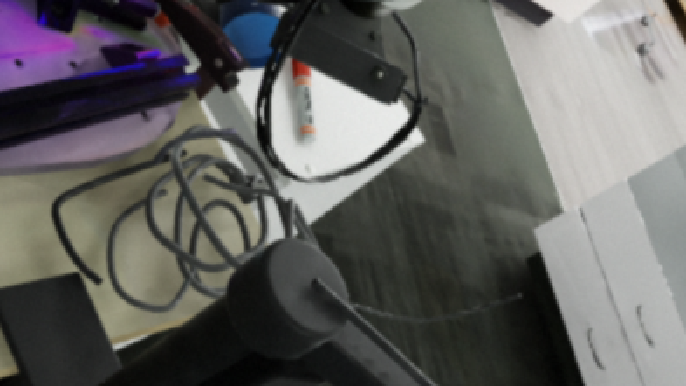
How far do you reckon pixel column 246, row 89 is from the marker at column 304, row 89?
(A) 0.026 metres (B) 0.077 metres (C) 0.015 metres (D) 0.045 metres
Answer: (B) 0.077 metres
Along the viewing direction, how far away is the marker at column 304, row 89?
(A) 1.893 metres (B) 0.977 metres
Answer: (B) 0.977 metres
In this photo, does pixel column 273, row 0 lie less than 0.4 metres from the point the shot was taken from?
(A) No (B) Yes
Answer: (A) No
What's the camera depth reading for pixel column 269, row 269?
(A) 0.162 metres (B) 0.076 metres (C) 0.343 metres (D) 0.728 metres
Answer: (C) 0.343 metres
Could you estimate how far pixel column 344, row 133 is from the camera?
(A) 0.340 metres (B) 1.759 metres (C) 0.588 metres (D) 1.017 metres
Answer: (D) 1.017 metres
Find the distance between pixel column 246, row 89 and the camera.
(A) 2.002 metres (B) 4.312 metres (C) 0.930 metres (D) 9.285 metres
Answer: (C) 0.930 metres
